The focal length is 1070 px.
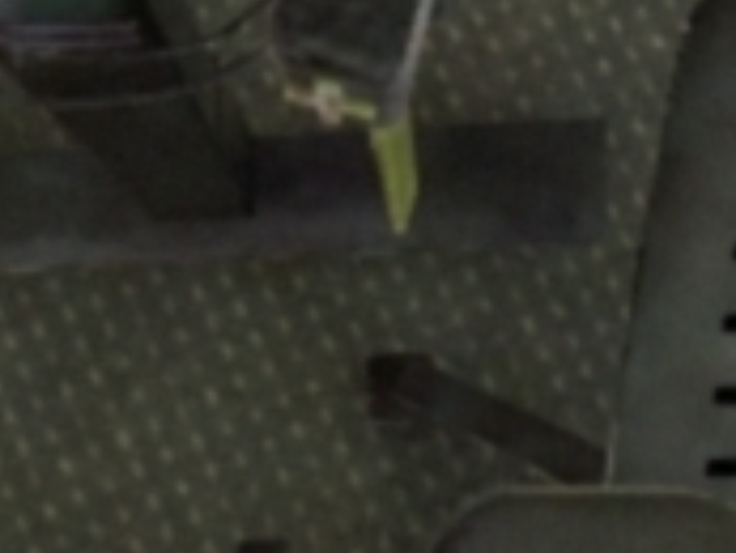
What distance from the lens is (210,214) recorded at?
2.516ft

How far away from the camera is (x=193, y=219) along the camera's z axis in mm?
779

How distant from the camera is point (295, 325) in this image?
850mm

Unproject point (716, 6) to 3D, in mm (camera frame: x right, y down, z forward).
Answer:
(125, -96, 387)

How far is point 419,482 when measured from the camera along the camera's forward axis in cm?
83.0

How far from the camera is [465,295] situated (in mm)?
851

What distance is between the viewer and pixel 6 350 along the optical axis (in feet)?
2.79

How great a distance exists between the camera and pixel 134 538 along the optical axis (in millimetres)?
827

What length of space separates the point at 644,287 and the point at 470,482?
0.49 m

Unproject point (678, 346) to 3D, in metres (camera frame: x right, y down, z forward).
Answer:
(0.108, 0.025, 0.368)

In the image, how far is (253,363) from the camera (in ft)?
2.77

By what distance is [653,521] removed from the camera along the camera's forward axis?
0.466 feet

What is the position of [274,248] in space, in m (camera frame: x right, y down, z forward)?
(-0.067, -0.019, 0.779)
